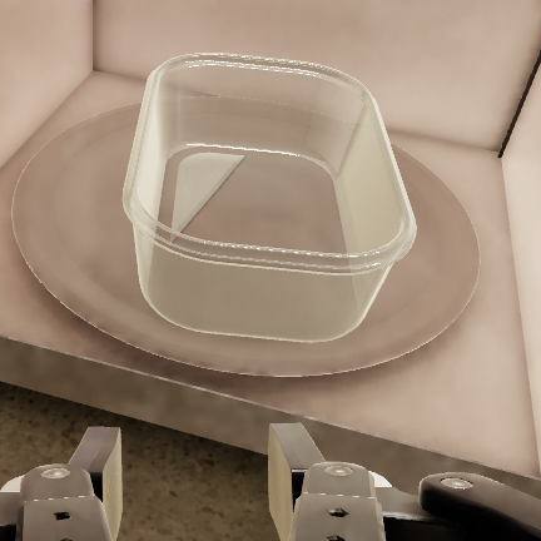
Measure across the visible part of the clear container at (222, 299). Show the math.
Real size: about 13.0 cm
Edge pixels: (124, 183), (413, 212)
Size in the image = sqrt((413 - 124)^2 + (212 - 183)^2) = 290 px
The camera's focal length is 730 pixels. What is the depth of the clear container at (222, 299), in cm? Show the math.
Distance from the camera = focal length * real size / size in the image = 730 * 13.0 / 290 = 32.7 cm
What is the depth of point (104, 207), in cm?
41.1
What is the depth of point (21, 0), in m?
0.43
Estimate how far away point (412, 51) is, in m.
0.50
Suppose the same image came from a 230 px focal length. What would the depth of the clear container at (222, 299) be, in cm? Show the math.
Distance from the camera = focal length * real size / size in the image = 230 * 13.0 / 290 = 10.3 cm
